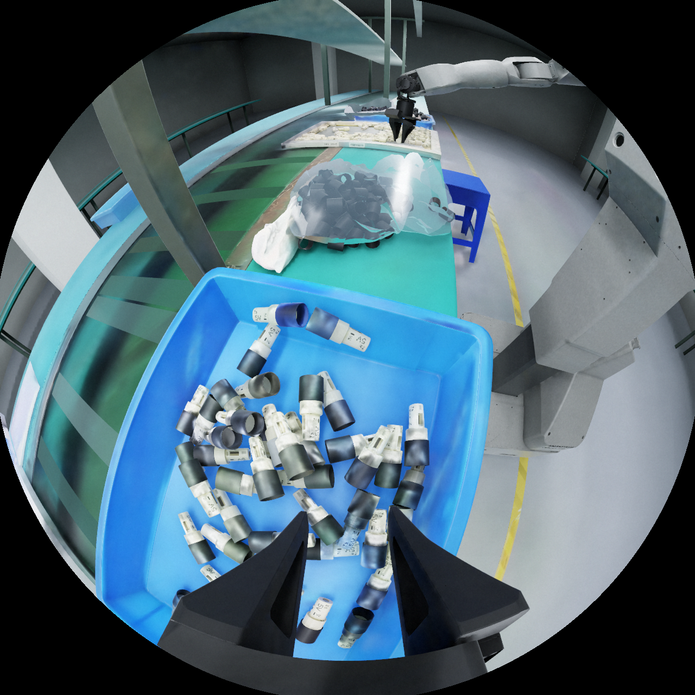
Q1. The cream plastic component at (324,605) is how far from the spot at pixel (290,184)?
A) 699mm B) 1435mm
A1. A)

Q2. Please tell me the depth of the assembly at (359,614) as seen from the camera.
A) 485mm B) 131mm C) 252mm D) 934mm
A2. B)

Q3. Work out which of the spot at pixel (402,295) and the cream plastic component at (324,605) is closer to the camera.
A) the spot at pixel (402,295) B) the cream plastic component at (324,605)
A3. B)

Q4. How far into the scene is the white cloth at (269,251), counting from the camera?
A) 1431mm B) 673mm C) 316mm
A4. C)

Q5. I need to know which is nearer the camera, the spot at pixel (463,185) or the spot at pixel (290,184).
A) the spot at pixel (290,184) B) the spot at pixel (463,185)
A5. A)

